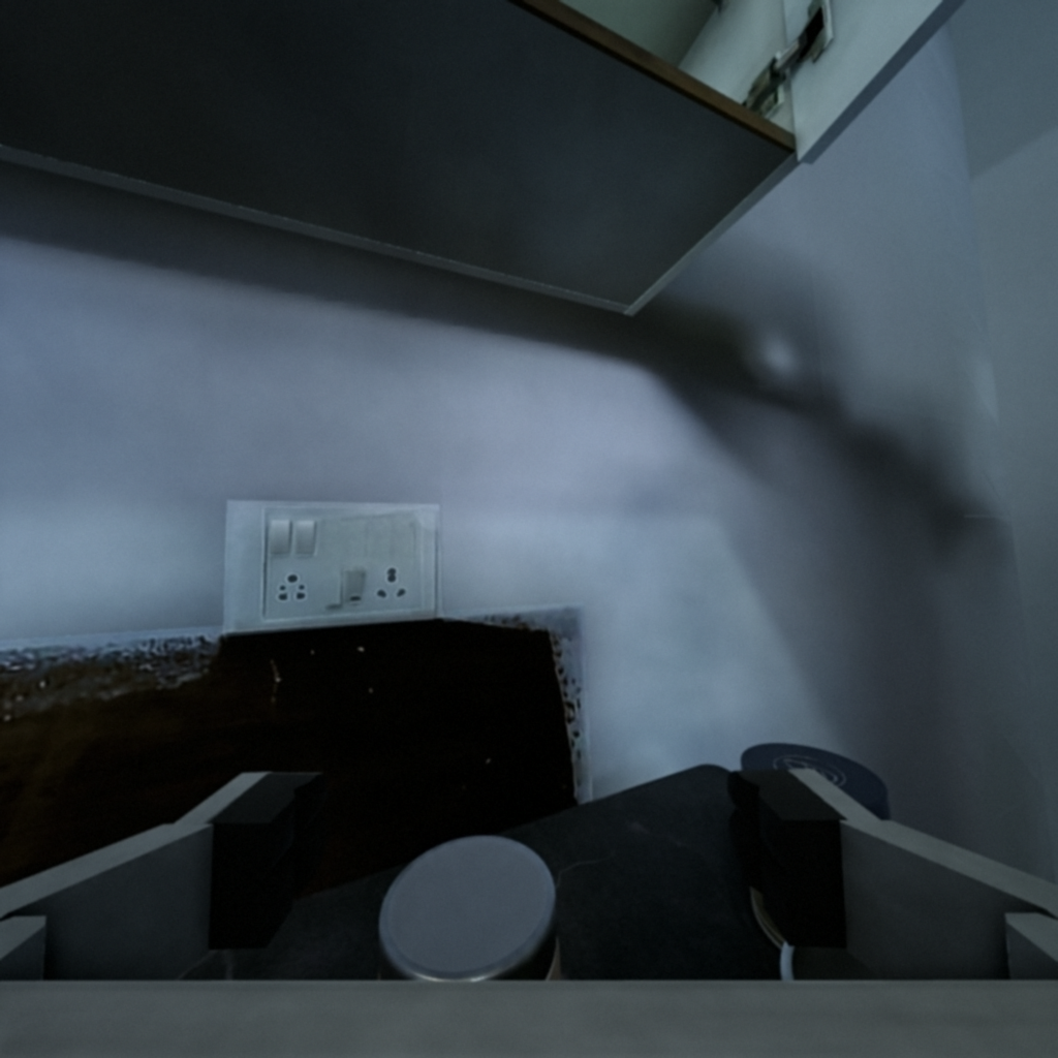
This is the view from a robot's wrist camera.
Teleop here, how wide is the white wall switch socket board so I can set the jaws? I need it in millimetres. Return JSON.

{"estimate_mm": 154}

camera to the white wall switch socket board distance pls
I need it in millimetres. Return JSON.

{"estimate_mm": 473}

